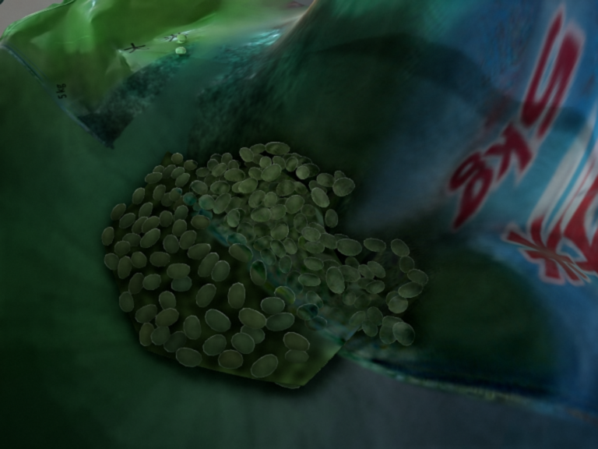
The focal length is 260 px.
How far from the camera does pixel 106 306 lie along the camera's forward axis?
4.57 inches

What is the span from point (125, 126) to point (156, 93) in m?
0.04

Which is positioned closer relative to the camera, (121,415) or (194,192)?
(121,415)

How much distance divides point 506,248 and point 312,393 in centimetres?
10.4

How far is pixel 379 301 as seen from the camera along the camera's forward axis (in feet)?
0.43

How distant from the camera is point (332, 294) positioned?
5.75 inches

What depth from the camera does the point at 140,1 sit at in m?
0.19

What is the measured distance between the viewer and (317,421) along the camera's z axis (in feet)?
0.29

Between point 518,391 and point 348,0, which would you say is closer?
point 518,391

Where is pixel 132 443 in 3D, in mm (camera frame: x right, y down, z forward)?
(-62, 82, 61)

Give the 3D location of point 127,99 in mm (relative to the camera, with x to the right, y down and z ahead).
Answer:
(-149, -108, 178)

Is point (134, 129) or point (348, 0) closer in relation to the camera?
point (348, 0)

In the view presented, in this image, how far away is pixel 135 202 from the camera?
15.7 centimetres

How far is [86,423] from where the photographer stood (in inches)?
2.23

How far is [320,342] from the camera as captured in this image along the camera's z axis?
4.71 inches

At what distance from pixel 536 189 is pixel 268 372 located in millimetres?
138

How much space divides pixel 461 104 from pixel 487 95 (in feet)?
0.04

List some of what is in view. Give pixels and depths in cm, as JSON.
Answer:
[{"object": "shelled beans", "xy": [269, 307], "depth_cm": 12.3}]
